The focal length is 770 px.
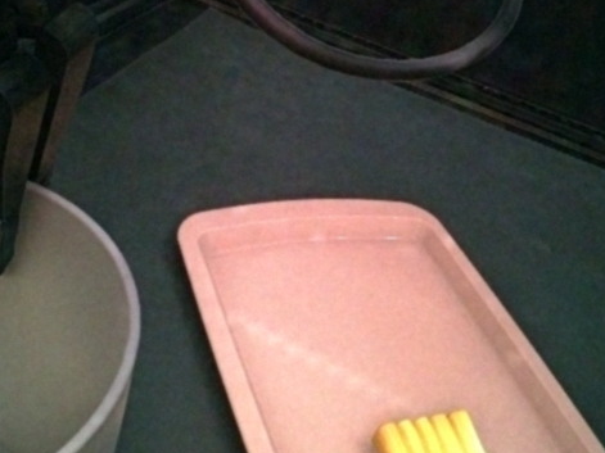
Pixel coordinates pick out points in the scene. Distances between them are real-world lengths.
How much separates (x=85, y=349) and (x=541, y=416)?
0.207 m

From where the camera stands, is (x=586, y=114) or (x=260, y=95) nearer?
(x=260, y=95)

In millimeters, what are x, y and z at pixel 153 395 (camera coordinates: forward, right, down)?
(310, -60, 69)

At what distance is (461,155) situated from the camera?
51.0 cm

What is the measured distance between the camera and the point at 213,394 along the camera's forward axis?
0.317 meters

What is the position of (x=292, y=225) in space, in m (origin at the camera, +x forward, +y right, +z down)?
(0.399, -0.005, -0.001)

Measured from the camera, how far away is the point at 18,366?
262 millimetres

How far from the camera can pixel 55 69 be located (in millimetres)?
204

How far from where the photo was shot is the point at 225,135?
467 millimetres

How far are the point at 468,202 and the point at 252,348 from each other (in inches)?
7.55

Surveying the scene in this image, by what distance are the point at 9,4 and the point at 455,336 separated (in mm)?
257

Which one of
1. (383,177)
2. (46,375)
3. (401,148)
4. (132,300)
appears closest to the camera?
(132,300)

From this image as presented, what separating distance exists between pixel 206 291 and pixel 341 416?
8.0 centimetres

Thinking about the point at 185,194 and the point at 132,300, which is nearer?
the point at 132,300

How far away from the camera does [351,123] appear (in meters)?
0.511

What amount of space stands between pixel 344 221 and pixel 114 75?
180 mm

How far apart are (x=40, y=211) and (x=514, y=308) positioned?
0.261 metres

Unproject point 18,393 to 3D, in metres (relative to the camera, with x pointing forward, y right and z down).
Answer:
(0.265, -0.099, 0.058)

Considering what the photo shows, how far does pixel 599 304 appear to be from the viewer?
422 mm

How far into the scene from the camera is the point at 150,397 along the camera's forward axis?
0.309m

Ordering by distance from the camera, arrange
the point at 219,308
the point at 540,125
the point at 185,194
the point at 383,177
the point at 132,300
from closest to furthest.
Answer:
the point at 132,300
the point at 219,308
the point at 185,194
the point at 383,177
the point at 540,125

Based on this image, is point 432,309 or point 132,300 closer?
point 132,300

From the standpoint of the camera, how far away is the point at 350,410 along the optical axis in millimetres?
325
